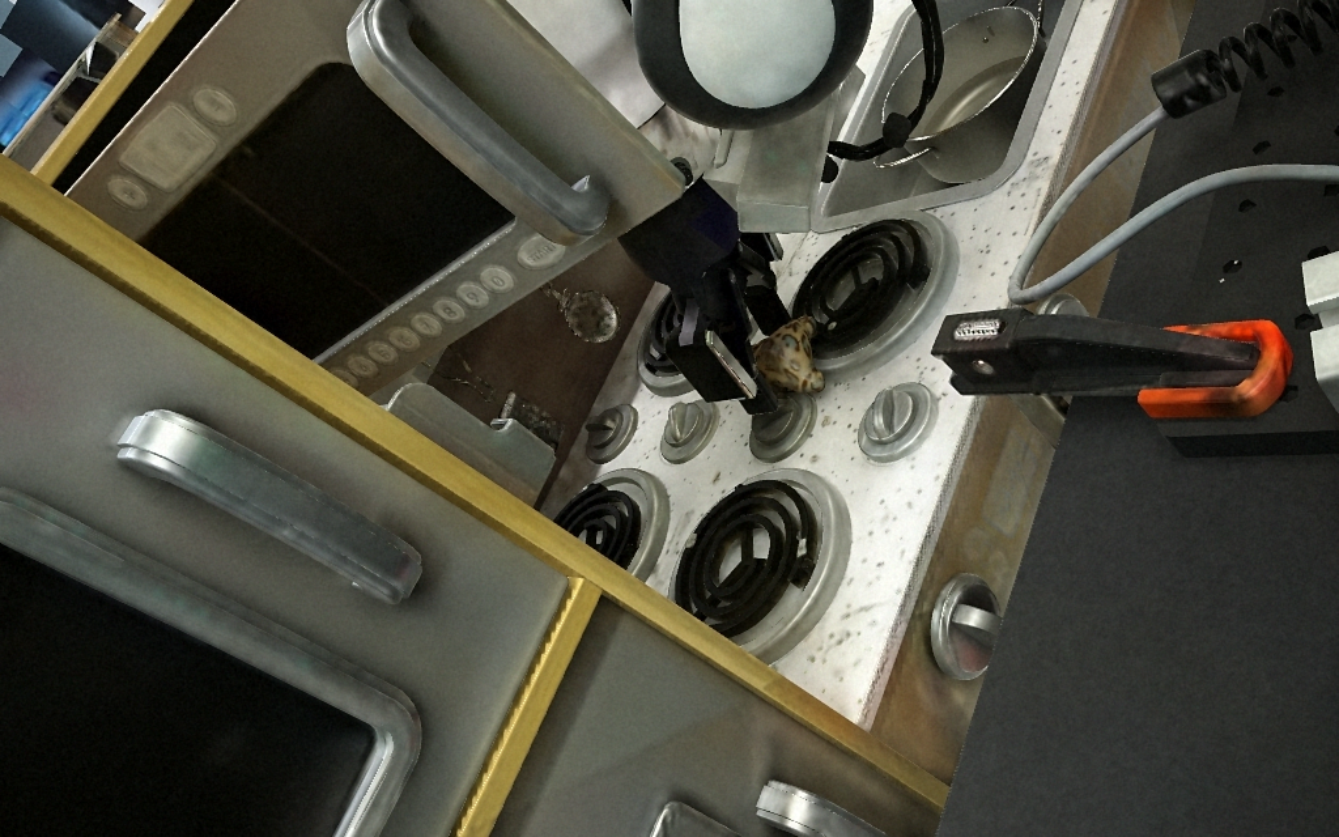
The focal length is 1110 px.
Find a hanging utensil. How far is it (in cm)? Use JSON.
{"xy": [591, 311], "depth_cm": 85.9}
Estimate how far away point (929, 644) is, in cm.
59.5
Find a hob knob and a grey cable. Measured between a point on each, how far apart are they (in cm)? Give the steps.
Hob knob: pixel (880, 423), depth ≈ 63.2 cm
Grey cable: pixel (1286, 175), depth ≈ 32.8 cm
Gap across the image ≈ 9.6 cm
Depth gap = 63.2 - 32.8 = 30.4 cm
Total distance = √(gap across the image² + depth gap²) = √(9.6² + 30.4²) = 31.9 cm
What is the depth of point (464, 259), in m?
0.472
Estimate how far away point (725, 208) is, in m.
0.612
